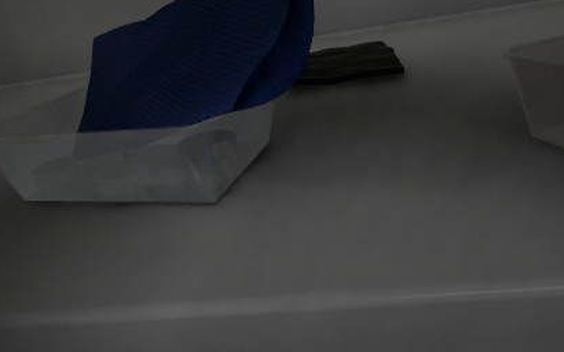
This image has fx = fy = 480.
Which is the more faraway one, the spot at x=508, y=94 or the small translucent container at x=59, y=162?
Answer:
the spot at x=508, y=94
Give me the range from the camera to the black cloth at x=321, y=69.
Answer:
roughly 0.469 metres
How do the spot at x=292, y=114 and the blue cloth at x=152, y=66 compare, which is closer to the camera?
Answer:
the blue cloth at x=152, y=66
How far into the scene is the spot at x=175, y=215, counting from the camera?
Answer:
roughly 0.248 metres
